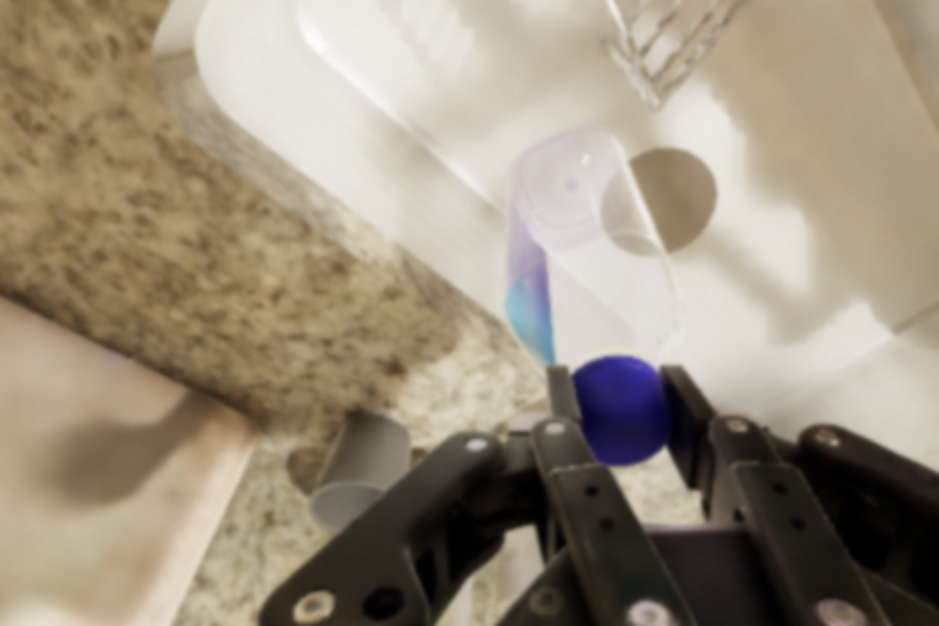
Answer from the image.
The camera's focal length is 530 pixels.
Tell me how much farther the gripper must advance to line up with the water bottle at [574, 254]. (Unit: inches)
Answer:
0.8 in.
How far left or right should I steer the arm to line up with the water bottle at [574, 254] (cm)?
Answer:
1.1 cm to the left.
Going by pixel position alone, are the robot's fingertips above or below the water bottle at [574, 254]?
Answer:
Below.
